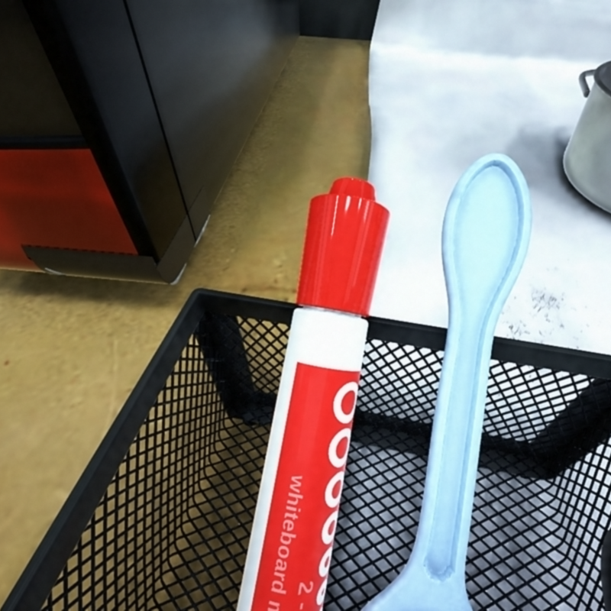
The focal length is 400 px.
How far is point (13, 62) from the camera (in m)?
0.098
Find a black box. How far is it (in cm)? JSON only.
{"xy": [596, 415], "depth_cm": 10.7}
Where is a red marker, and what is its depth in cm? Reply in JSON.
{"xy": [311, 509], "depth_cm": 7.7}
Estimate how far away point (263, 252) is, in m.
0.209
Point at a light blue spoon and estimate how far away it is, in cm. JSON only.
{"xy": [472, 221], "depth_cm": 9.4}
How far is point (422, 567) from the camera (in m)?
0.079
